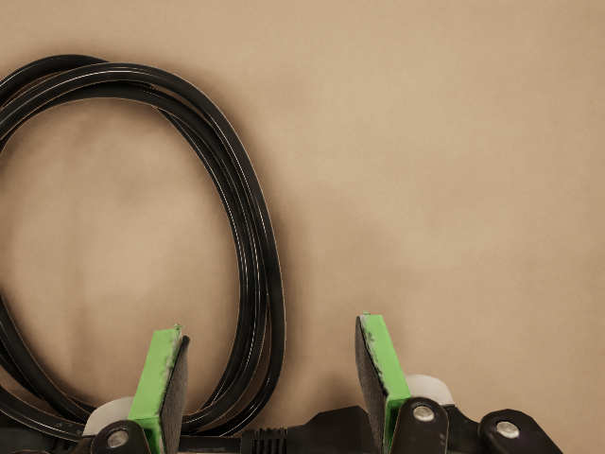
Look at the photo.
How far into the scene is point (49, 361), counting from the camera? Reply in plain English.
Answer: Maybe 7.8 inches.
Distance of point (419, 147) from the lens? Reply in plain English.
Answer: Its depth is about 7.9 inches.
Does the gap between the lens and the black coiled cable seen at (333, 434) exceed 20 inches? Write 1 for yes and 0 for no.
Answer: 0
